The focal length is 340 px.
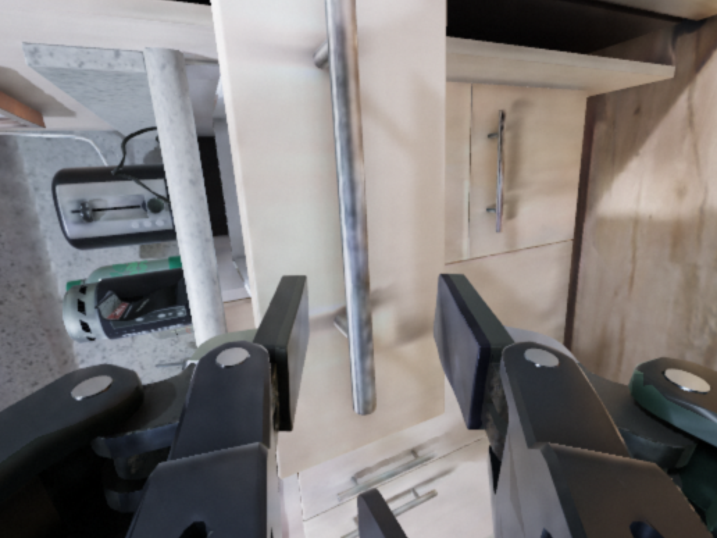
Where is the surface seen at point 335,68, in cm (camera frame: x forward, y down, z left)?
(13.0, -7.7, 0.9)

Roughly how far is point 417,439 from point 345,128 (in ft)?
2.224

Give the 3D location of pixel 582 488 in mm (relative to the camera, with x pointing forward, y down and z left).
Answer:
(33, 20, -21)

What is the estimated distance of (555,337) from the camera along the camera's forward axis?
800 mm

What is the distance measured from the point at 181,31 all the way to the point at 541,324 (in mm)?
806

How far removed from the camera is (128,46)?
0.344 m

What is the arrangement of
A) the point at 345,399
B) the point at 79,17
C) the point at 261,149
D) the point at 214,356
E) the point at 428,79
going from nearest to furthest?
the point at 214,356 → the point at 261,149 → the point at 428,79 → the point at 345,399 → the point at 79,17

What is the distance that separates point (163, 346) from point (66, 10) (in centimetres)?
89.4

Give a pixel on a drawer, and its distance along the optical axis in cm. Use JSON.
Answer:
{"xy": [527, 150], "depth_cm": 63.9}

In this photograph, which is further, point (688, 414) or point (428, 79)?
point (428, 79)

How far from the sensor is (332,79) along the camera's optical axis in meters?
0.132

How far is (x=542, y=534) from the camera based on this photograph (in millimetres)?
37

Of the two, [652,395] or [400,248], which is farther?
[400,248]

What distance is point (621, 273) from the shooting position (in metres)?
0.770

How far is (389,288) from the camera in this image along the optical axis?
0.197 m

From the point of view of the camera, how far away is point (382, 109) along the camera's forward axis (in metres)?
0.171

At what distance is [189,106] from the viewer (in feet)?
1.240

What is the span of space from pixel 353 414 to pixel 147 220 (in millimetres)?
594
